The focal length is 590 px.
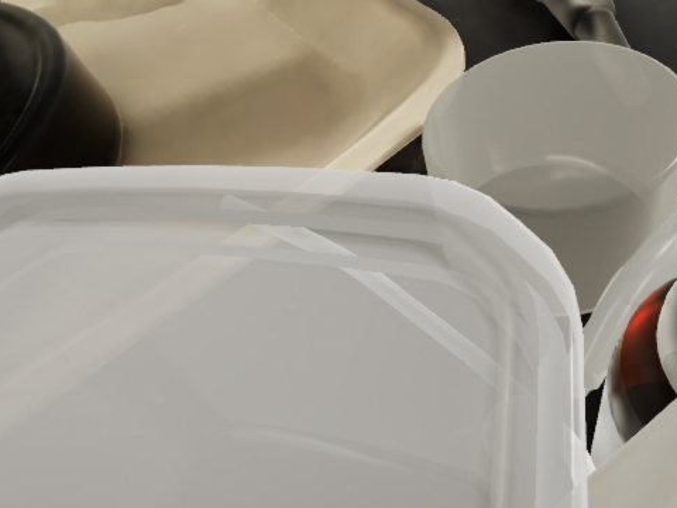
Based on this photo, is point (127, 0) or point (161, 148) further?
point (127, 0)

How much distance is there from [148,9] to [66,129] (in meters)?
0.120

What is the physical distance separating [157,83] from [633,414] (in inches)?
7.87

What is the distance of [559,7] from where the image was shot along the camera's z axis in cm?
16.8

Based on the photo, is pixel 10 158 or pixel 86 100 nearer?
pixel 10 158

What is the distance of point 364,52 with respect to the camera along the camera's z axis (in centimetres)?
18.1

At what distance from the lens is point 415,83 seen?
150mm

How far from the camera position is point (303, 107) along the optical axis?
18.2 centimetres

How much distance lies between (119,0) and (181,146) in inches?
5.41

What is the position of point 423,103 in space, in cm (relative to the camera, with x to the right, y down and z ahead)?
(2.0, -3.6, 14.0)

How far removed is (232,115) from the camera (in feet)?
0.626

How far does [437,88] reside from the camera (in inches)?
5.63

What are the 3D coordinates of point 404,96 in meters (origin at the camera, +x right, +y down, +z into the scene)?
(0.017, -0.040, 0.150)

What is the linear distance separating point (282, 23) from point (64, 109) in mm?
89

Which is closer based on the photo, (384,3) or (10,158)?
(10,158)

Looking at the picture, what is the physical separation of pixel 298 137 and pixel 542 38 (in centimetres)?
8.0

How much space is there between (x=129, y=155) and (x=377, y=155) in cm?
10.1

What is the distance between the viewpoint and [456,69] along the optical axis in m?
0.146

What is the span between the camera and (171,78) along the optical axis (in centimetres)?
21.8

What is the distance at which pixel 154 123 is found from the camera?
20.1 cm

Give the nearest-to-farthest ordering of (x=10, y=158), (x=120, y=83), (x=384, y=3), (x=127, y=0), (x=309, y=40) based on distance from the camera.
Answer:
(x=10, y=158), (x=384, y=3), (x=309, y=40), (x=120, y=83), (x=127, y=0)

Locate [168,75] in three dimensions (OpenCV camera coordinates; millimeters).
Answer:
(-65, -68, 220)

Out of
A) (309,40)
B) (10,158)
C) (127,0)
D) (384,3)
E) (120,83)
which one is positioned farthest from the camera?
(127,0)
